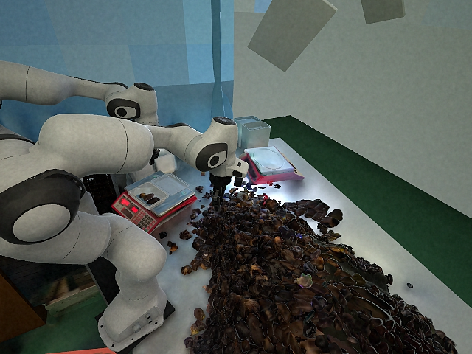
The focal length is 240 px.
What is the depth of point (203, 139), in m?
0.649
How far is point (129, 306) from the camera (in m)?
0.746
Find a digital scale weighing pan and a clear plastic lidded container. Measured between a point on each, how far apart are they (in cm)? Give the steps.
Digital scale weighing pan: pixel (180, 196), depth: about 119.0 cm
Clear plastic lidded container: pixel (167, 181), depth: about 127.2 cm
Offset across the image: about 11.6 cm
Depth offset = 127.2 - 119.0 = 8.2 cm
Total distance = sqrt(offset across the image^2 + depth offset^2) = sqrt(11.6^2 + 8.2^2) = 14.2 cm
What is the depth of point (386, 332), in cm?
71.3
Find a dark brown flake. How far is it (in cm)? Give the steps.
Location: (253, 323)
Opposite edges: (235, 329), (266, 329)
Apparent size = 266 - 235 = 31 px
Actual size: about 9.2 cm
Distance = focal length * actual size / apparent size = 240 * 9.2 / 31 = 71.2 cm
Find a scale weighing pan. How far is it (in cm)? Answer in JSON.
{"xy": [262, 156], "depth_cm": 154.4}
